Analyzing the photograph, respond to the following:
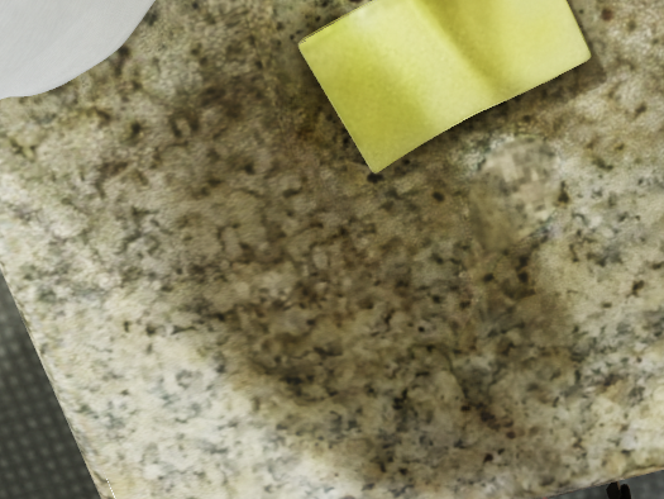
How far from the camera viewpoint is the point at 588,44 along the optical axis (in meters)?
0.453

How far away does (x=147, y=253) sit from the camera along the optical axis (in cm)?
49.7

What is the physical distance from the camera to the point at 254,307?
1.649 ft

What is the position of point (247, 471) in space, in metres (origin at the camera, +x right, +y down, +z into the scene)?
(-0.046, 0.121, 0.532)

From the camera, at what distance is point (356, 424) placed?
52.0cm

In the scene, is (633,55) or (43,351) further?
(43,351)

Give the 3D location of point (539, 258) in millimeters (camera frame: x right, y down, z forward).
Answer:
(104, 5, 486)

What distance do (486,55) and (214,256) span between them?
0.168 meters

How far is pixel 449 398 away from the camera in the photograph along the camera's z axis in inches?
20.17

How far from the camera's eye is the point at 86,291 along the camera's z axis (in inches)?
19.88

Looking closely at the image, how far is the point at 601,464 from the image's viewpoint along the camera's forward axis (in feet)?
1.704

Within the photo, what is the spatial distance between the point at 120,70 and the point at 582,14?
0.721 ft

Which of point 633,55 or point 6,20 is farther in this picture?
point 633,55

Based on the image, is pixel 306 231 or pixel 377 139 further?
pixel 306 231

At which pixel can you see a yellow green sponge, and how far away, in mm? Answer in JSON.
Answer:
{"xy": [474, 14], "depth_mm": 433}

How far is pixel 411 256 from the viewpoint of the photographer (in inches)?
19.27

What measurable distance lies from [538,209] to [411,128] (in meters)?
0.078

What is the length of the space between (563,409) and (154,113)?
259 mm
